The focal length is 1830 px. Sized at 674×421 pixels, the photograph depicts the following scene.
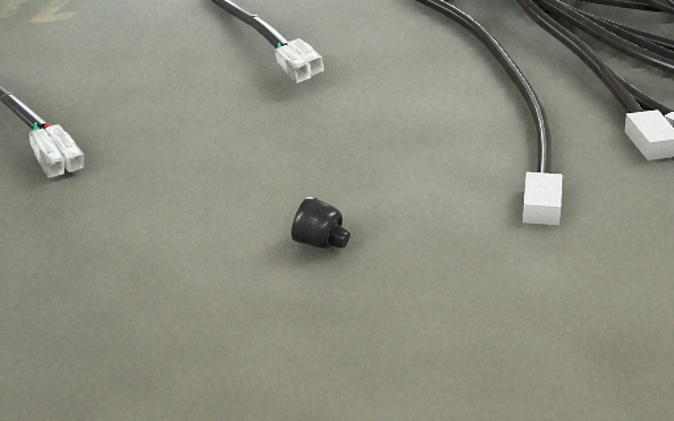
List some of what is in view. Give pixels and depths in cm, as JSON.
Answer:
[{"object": "black cap", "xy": [321, 228], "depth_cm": 71.7}]

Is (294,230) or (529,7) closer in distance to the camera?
(294,230)

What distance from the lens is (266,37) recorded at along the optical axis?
865mm

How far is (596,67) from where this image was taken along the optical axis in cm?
84.3

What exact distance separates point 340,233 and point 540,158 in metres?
0.107

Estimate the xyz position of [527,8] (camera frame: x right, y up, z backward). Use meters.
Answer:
(0.092, 0.098, -0.888)

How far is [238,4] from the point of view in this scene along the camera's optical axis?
90.4 cm

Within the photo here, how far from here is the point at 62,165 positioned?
2.529 feet

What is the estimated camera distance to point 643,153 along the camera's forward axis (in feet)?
2.604

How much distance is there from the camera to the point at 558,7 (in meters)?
0.877

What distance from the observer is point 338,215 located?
2.371 ft

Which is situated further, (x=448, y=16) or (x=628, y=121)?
(x=448, y=16)

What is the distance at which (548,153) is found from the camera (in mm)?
783

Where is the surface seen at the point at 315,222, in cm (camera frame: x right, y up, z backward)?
(-0.9, -0.5, -71.8)

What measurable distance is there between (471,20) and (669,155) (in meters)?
0.144

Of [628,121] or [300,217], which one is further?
[628,121]

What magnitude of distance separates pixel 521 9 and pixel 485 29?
25mm
